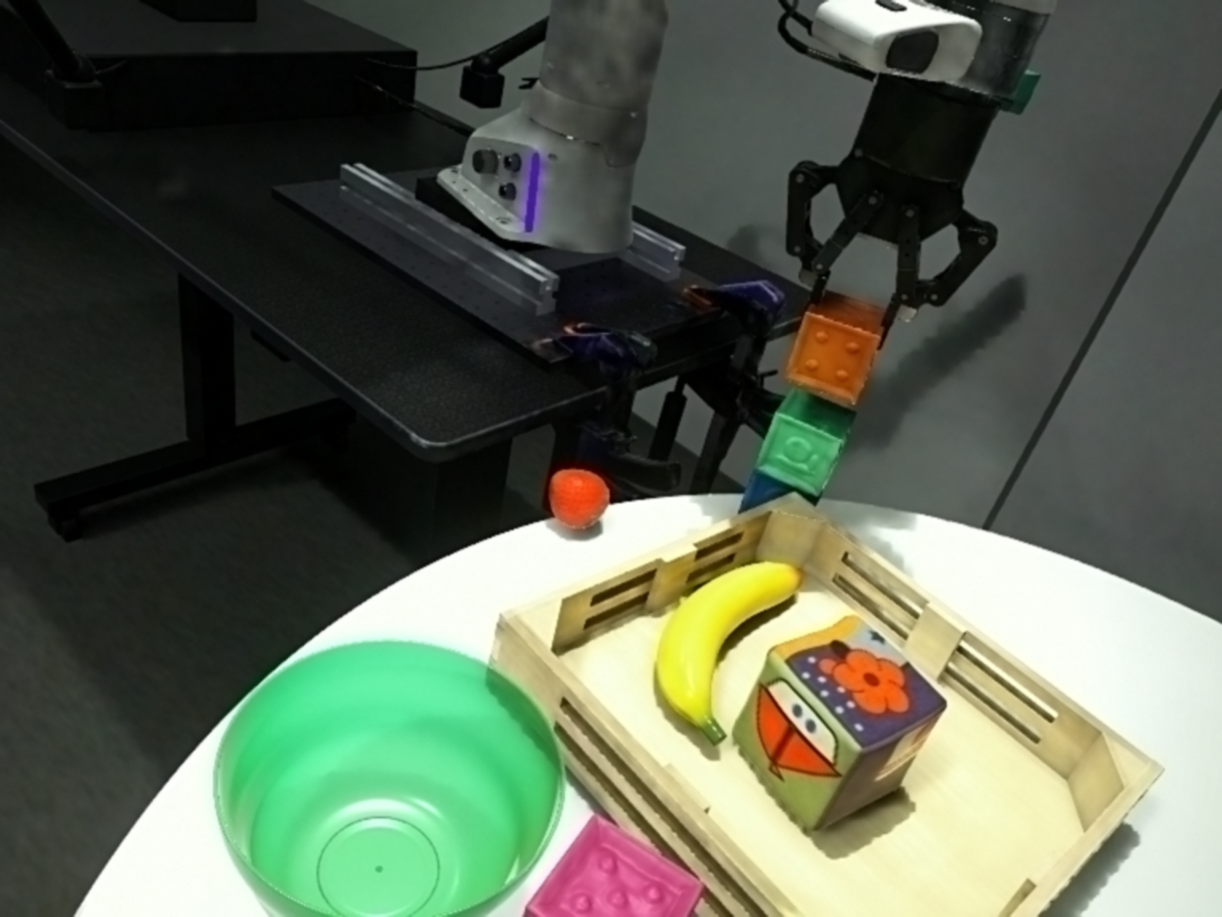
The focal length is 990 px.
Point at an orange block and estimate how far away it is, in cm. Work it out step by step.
Location: (844, 341)
Edge pixels: (820, 391), (853, 297)
Size in pixels = √((853 − 820)² + (391 − 297)²) = 100 px
Actual size ≈ 7.4 cm
Depth = focal length × actual size ÷ size in pixels = 990 × 7.4 ÷ 100 = 73.3 cm
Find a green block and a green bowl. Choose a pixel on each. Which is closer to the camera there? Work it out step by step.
Green block: pixel (820, 425), depth ≈ 74.5 cm
Green bowl: pixel (344, 801), depth ≈ 50.7 cm
Comparison: 50.7 < 74.5
Closer: green bowl
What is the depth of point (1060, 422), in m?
1.702
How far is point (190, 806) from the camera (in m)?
0.492
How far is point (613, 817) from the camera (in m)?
0.541
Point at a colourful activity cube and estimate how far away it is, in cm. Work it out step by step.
Location: (852, 686)
Edge pixels: (767, 779), (902, 655)
Size in pixels = √((902 − 767)² + (779 − 655)²) = 183 px
Actual size ≈ 10.6 cm
Depth = focal length × actual size ÷ size in pixels = 990 × 10.6 ÷ 183 = 57.3 cm
